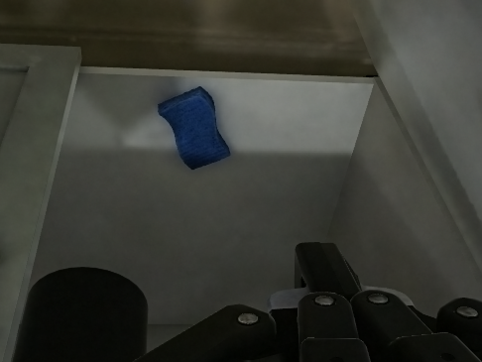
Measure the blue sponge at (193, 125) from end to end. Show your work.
Physical span ≈ 11.4 cm
Edges: (180, 94), (209, 163)
Apparent span = √((209 - 180)² + (163 - 94)²) = 75 px
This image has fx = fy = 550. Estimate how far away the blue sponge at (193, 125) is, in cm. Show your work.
Depth = focal length × physical span / apparent span = 550 × 11.4 / 75 = 83.6 cm
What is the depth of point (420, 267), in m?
0.631
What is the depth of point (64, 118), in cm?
63.6
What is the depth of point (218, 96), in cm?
78.1
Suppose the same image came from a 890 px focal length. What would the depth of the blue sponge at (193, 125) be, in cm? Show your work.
Depth = focal length × physical span / apparent span = 890 × 11.4 / 75 = 135.3 cm
